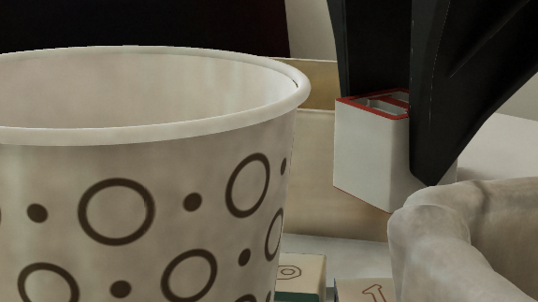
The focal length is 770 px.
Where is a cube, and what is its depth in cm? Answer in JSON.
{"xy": [385, 165], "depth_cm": 23.6}
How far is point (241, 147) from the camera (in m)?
0.148
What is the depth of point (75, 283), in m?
0.141
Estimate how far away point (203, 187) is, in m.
0.144
